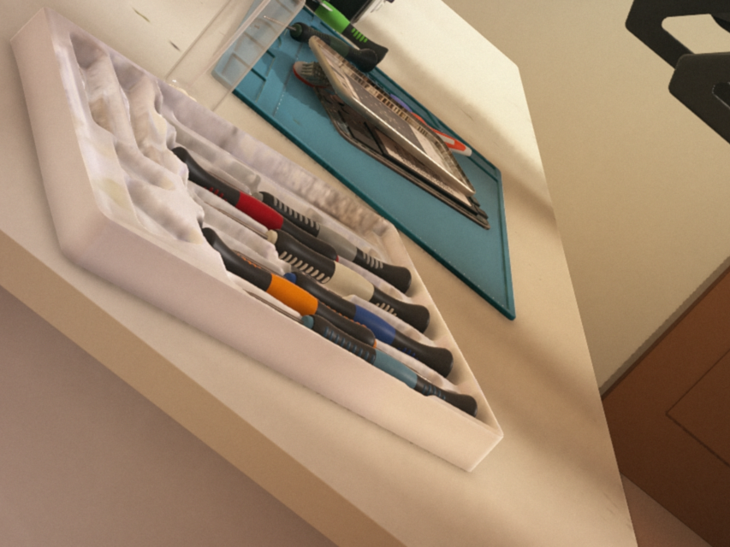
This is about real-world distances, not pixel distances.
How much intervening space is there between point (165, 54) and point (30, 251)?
33.3cm

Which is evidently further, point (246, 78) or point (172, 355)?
point (246, 78)

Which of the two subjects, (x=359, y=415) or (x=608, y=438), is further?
(x=608, y=438)

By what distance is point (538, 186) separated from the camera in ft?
4.53

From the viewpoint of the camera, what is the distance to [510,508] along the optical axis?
756 millimetres

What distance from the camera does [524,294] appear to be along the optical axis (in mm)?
1072

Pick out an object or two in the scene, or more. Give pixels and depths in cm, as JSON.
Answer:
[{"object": "phone back cover", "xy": [435, 149], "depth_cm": 116.6}]

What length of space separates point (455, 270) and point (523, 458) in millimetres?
191

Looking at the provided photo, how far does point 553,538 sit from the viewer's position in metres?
0.77

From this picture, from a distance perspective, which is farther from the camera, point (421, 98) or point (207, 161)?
point (421, 98)

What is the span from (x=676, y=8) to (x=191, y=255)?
0.23m

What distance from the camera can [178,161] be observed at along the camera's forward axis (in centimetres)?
72.9

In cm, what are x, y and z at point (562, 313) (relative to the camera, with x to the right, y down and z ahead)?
(13.0, 2.6, 110.5)

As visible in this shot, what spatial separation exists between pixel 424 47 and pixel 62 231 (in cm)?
90.3

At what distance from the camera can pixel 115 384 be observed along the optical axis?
67.7cm

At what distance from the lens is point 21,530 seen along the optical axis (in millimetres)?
702

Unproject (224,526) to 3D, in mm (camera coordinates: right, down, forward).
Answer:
(-58, 105, 697)

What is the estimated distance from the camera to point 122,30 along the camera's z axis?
35.76 inches
